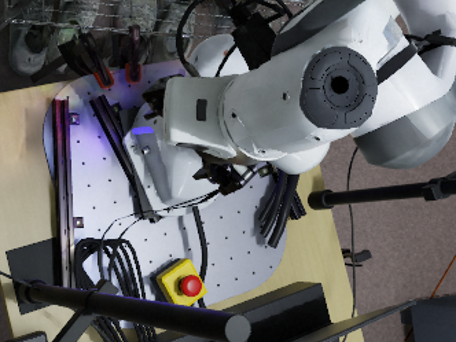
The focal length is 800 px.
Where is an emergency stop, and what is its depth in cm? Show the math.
Location: (188, 287)
Endpoints: (159, 295), (197, 273)
Apparent size = sqrt((197 - 159)**2 + (295 - 273)**2) = 44 px
True size ~ 7.8 cm
Distance = focal length * true size / apparent size = 800 * 7.8 / 44 = 141.8 cm
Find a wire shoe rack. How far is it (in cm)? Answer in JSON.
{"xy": [13, 15], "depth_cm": 197.1}
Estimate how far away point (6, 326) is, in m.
2.028
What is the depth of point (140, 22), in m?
2.230
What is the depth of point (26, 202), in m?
1.375
